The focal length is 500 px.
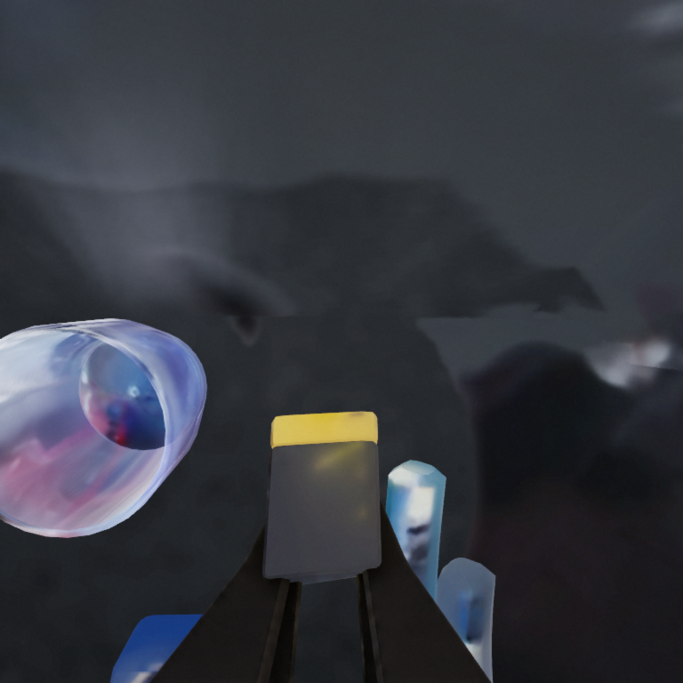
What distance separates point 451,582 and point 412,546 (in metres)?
0.029

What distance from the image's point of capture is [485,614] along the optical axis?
0.228 meters

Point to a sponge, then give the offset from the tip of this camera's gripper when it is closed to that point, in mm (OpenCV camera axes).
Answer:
[309,454], offset (-3, -16, -36)

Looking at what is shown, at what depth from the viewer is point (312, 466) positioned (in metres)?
0.095

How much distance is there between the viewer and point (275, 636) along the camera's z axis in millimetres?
86

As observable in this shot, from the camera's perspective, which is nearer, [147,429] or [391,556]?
[391,556]

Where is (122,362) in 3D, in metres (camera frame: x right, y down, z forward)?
(-0.097, 0.009, 0.222)

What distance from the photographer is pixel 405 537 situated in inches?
8.83

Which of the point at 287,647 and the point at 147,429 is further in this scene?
the point at 147,429

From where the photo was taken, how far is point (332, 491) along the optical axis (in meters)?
0.094

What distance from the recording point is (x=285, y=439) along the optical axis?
0.097 m

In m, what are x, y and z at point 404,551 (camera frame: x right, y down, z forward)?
(0.028, 0.094, 0.225)

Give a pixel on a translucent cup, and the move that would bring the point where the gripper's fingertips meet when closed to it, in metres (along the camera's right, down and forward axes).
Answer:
(124, 429), offset (-0.094, 0.002, 0.094)

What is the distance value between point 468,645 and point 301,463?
0.612 feet

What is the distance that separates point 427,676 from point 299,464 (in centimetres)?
3.9

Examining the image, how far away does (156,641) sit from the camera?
22.0 centimetres

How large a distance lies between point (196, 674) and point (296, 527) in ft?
0.086

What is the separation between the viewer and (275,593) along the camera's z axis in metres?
0.087

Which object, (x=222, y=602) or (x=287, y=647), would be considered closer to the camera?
(x=222, y=602)
